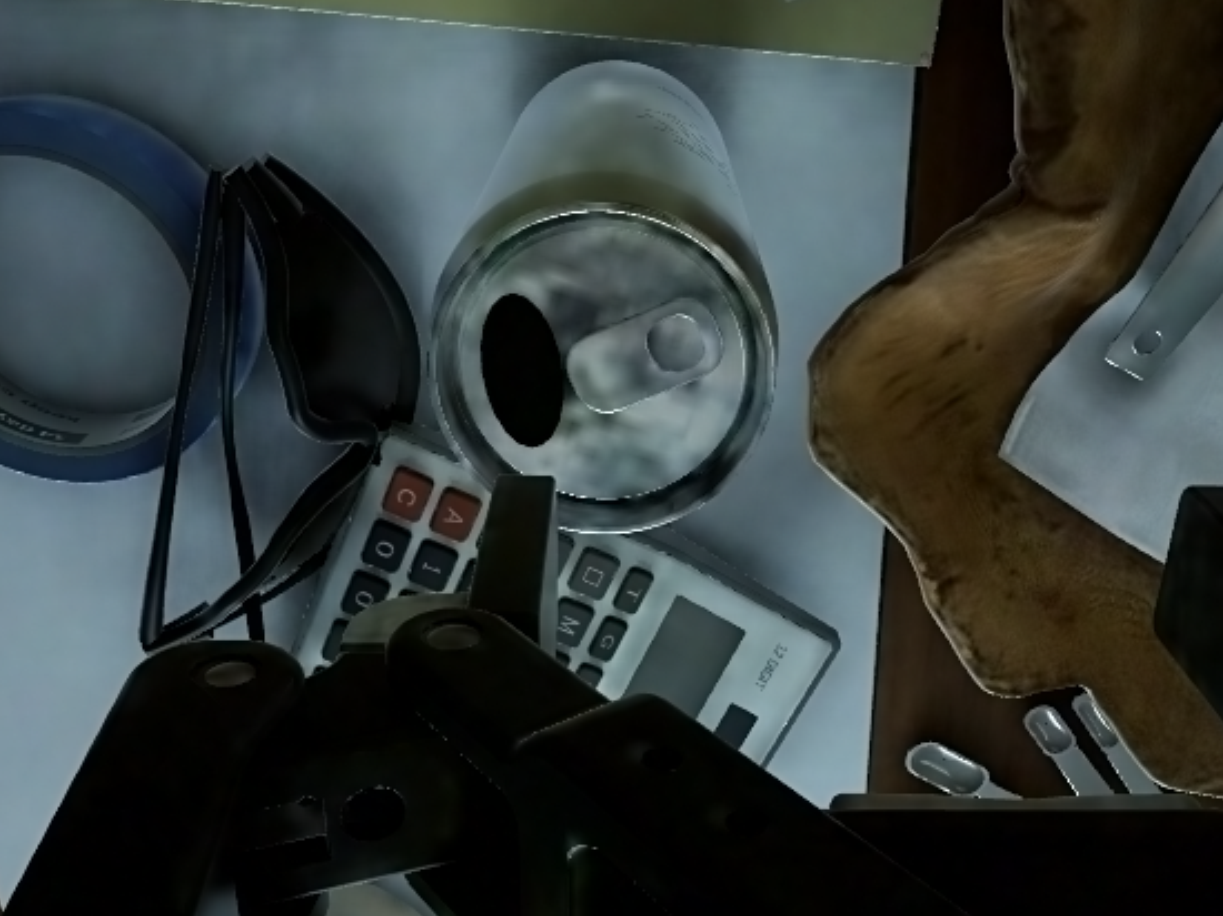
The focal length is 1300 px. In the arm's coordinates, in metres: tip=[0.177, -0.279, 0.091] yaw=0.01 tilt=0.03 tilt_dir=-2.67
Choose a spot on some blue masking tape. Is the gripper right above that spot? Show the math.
Blue masking tape: at (94, 452)
Where the gripper would land: (747, 204)
Offset right in the picture ≈ -0.170 m
Offset up in the picture ≈ -0.064 m
Picture right, in the arm's axes = (cos(yaw), sin(yaw)) = (cos(0.01), sin(0.01)) = (1.000, 0.010)
Picture up, in the arm's axes = (-sin(yaw), cos(yaw)) = (-0.010, 1.000)
Move = offset right × picture right + offset up × picture up = -0.170 × (1.000, 0.010) + (-0.064) × (-0.010, 1.000) = (-0.169, -0.066) m
Target = tip + move = (0.177, -0.279) + (-0.169, -0.066) = (0.008, -0.345) m
Distance to move = √((-0.169)² + (-0.066)²) = 0.181 m
Lined up (within 0.02 m)? 0.181 ≥ 0.02, so no
